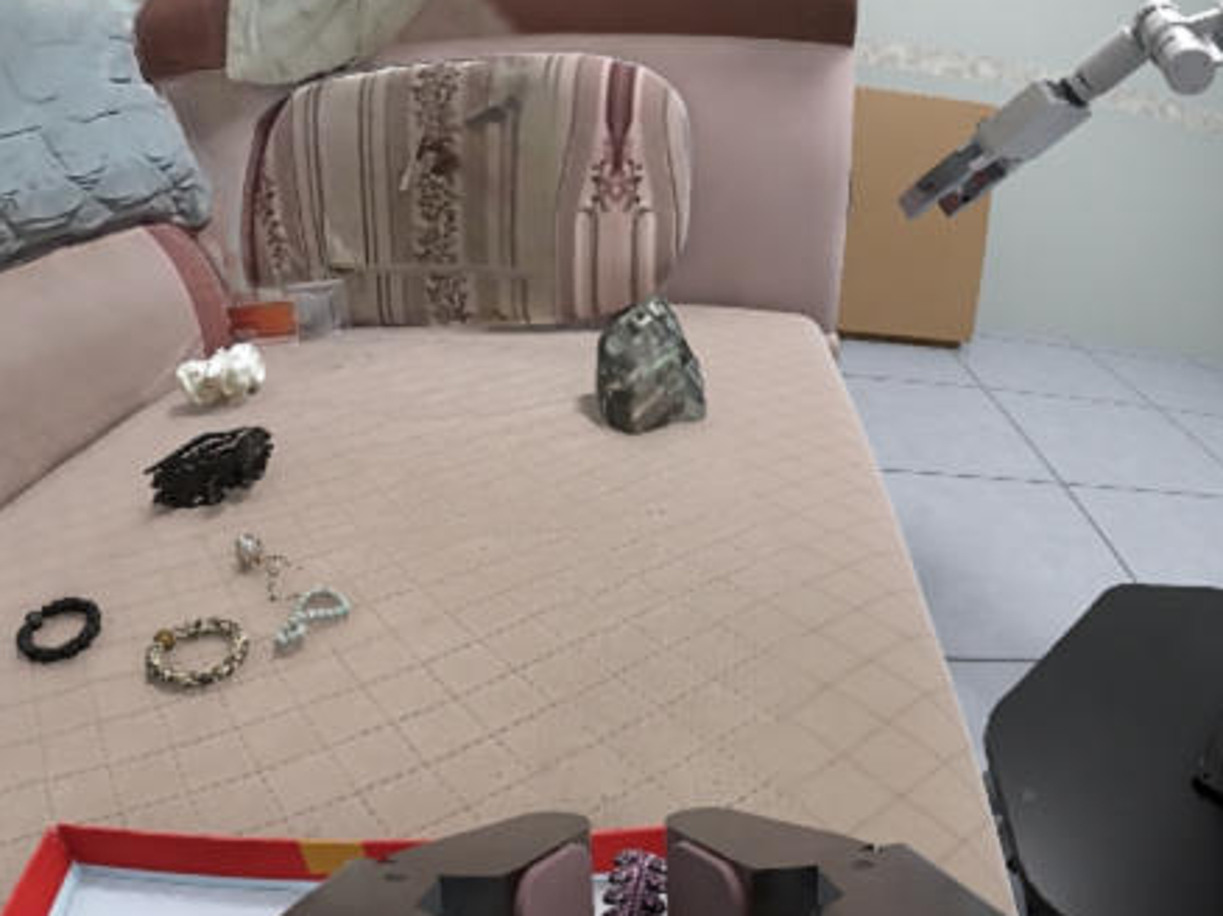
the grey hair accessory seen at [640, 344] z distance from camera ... 67.8 cm
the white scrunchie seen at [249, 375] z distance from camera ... 68.8 cm
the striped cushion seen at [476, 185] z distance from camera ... 86.5 cm
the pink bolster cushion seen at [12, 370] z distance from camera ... 55.8 cm
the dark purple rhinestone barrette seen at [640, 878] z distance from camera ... 19.4 cm
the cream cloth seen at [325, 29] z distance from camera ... 90.7 cm
